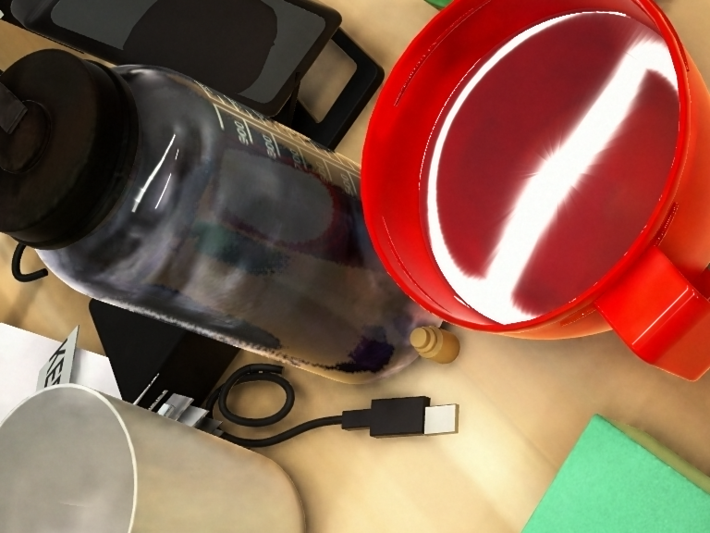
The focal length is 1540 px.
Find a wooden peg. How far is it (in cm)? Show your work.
Location: (441, 353)
Edges: (428, 358), (440, 328)
Apparent size = sqrt((440 - 428)^2 + (358 - 328)^2) = 32 px
True size: about 1.4 cm
Depth = focal length * true size / apparent size = 1540 * 1.4 / 32 = 67.4 cm
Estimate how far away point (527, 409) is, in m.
0.623
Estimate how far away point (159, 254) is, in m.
0.539
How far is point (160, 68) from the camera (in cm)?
56.1
